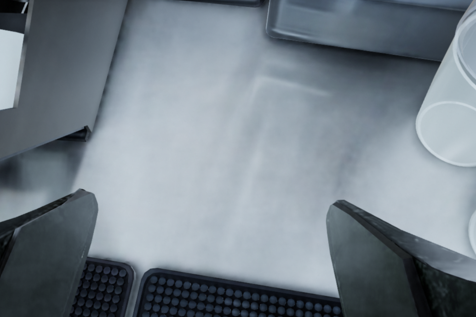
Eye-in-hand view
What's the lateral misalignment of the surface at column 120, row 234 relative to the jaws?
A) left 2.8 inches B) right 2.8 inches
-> A
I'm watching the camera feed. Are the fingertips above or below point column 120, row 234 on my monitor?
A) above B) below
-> A
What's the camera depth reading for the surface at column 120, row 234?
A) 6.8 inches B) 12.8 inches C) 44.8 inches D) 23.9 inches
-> B
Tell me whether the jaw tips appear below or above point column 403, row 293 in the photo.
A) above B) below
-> A
